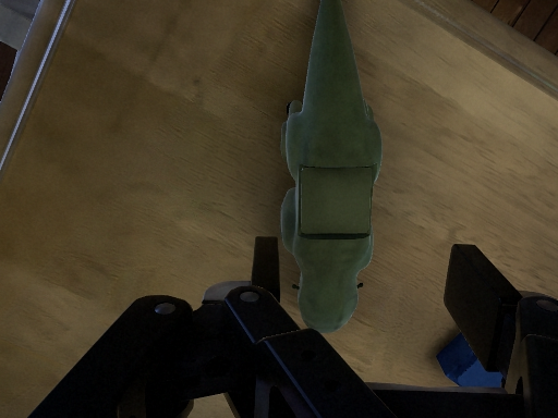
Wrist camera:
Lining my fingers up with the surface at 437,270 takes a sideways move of 0.064m right.
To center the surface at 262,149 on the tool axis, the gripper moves 0.033m left and 0.012m up.
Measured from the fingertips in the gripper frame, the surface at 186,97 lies 0.070m left, 0.038m up and 0.112m forward.
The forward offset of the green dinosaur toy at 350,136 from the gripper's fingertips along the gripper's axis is 0.059m.
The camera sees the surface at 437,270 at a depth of 0.298m.
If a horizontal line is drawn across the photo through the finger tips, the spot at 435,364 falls below it.
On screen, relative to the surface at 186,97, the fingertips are lower.
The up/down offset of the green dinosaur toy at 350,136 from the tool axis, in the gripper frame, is 0.029m up.
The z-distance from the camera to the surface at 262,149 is 0.274m.
